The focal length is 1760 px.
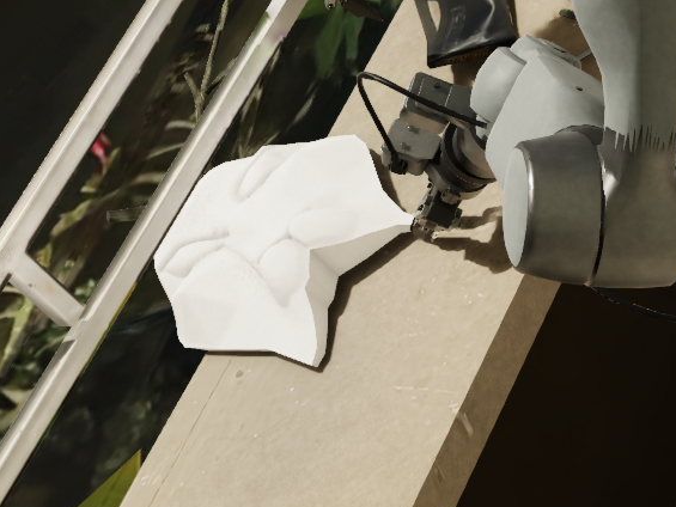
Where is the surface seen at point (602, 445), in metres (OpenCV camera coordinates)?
(0.301, 0.219, 2.000)

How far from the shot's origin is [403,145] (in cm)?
161.7

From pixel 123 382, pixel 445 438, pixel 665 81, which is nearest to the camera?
pixel 665 81

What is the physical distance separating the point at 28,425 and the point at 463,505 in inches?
17.91

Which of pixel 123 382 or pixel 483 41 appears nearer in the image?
pixel 483 41

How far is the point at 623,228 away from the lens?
1.102 m

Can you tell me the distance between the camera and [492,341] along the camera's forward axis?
5.284ft

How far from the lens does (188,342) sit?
1.866 m

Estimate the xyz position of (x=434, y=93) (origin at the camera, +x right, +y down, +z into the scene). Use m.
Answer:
(0.084, -0.139, 1.533)

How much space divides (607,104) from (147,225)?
2.690 ft

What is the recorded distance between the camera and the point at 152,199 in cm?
187.3

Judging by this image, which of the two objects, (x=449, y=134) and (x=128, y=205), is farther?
(x=128, y=205)

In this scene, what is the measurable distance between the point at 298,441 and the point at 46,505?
1.272 metres

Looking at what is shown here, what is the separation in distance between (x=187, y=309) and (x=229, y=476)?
21.5 cm

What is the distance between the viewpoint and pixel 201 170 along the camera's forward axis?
189.6 centimetres

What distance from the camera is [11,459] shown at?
5.627ft

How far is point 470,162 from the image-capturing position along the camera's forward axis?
1558 millimetres
